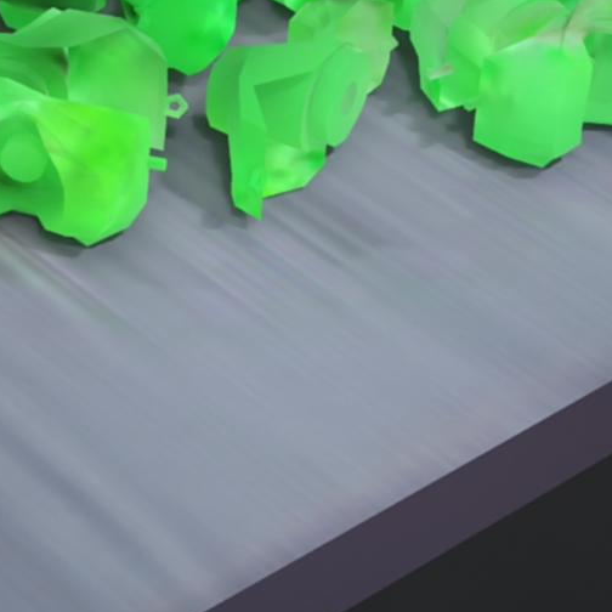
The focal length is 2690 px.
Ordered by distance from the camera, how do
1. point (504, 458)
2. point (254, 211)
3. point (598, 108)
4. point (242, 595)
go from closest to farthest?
1. point (242, 595)
2. point (504, 458)
3. point (254, 211)
4. point (598, 108)

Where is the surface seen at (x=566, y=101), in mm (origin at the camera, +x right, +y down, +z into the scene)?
(53, -42, 547)

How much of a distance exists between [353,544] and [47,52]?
129mm

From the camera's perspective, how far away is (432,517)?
49.4 cm

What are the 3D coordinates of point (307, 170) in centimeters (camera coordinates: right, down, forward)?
(0.0, -2.8, 55.8)

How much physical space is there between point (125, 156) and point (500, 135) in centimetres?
8.4

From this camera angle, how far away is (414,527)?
492 millimetres

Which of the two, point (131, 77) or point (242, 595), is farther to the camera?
point (131, 77)

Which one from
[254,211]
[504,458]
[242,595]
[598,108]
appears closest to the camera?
[242,595]

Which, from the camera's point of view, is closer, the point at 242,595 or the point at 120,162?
the point at 242,595

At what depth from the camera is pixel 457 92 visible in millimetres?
584

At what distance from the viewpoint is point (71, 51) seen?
22.23 inches

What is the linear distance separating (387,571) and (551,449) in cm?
4.2

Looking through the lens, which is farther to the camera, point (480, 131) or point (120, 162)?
point (480, 131)

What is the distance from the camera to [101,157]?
51.8 cm

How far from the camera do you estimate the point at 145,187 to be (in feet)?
1.75

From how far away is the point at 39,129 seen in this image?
52.0cm

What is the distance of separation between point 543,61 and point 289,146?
0.180 feet

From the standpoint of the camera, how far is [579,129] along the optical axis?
0.56 metres

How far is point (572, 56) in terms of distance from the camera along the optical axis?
552 millimetres

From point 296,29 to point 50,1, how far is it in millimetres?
53

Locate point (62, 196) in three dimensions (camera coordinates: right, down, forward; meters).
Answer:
(-0.049, -0.022, 0.535)

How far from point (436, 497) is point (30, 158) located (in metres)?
0.11
